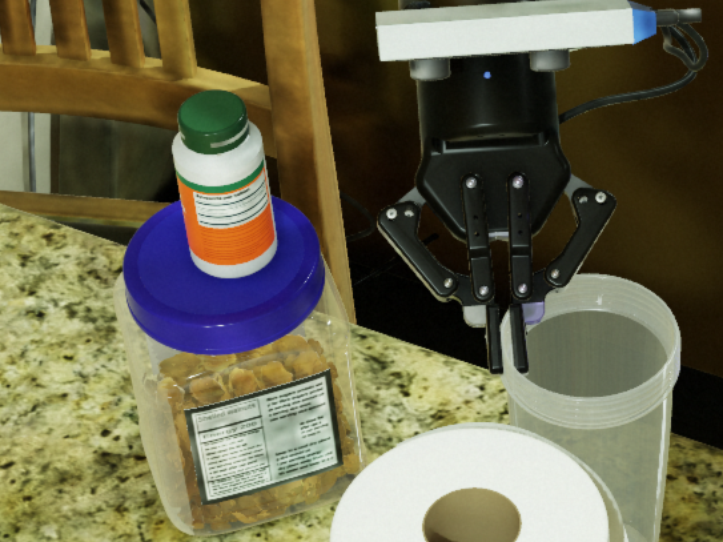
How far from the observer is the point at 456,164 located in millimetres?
1752

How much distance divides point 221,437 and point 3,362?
0.24m

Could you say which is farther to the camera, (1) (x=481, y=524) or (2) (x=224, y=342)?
(2) (x=224, y=342)

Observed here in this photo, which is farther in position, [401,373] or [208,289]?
[401,373]

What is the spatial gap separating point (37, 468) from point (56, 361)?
0.09 metres

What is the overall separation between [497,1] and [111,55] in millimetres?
949

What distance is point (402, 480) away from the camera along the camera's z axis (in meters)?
1.58

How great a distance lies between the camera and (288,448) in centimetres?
190.3

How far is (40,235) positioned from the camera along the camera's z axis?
7.049 ft

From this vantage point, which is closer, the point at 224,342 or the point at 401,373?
the point at 224,342

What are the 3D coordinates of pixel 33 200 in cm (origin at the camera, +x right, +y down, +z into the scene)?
(-27.2, -5.9, 271.8)

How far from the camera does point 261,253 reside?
6.053ft

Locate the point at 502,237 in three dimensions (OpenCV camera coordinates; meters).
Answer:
(0.076, -0.018, 1.755)

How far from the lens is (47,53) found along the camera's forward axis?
2657 mm

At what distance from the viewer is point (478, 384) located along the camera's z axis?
2014 millimetres

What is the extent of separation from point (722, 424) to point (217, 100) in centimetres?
157.6

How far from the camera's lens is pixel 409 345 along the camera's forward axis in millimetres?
2046
